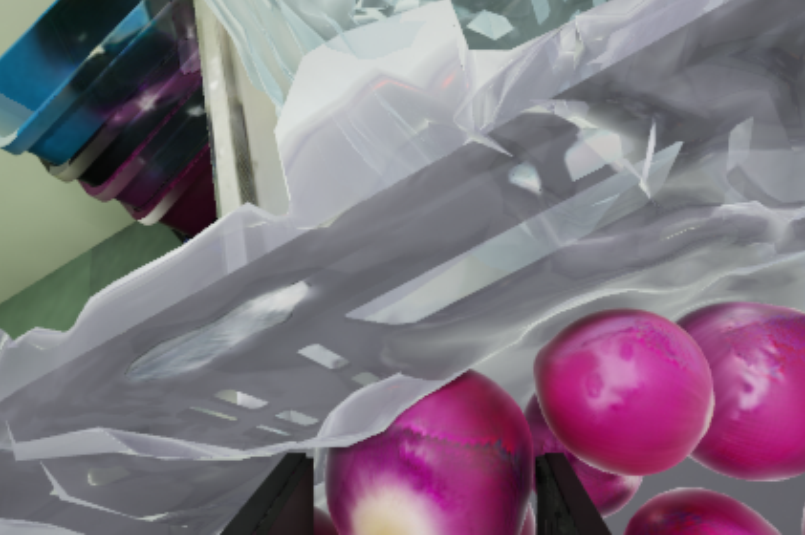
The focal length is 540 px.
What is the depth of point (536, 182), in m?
0.141
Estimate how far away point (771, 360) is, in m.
0.207
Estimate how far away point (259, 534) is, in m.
0.132
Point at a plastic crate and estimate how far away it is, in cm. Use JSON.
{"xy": [194, 344], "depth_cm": 14.9}
